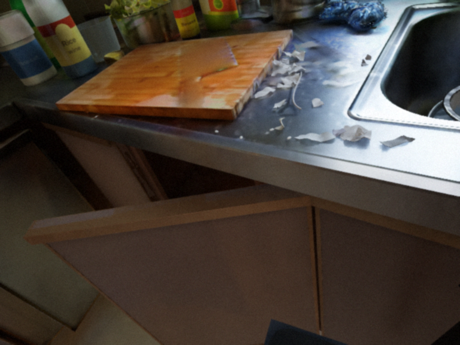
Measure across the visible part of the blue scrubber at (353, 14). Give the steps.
Actual size ≈ 13.5 cm
Edge pixels: (319, 14), (387, 14)
Size in the image = 387 - 319 = 68 px
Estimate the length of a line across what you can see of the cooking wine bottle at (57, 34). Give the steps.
Actual size ≈ 7.6 cm
Edge pixels: (46, 42), (75, 24)
Size in the image = √((75 - 46)² + (42 - 24)²) = 34 px
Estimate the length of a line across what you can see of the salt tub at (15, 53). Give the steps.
Actual size ≈ 8.7 cm
Edge pixels: (4, 58), (36, 39)
Size in the image = √((36 - 4)² + (58 - 39)²) = 37 px
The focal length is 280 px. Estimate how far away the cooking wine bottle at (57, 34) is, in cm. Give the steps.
Distance = focal length × actual size / size in the image = 280 × 7.6 / 34 = 62.6 cm
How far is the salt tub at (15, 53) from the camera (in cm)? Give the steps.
Distance = focal length × actual size / size in the image = 280 × 8.7 / 37 = 65.8 cm
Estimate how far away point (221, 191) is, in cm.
39.4
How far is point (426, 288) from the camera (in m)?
0.375
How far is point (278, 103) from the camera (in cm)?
38.8
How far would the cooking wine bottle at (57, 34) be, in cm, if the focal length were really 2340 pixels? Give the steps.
Distance = focal length × actual size / size in the image = 2340 × 7.6 / 34 = 523.1 cm
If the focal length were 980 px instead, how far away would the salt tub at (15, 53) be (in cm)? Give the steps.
Distance = focal length × actual size / size in the image = 980 × 8.7 / 37 = 230.4 cm
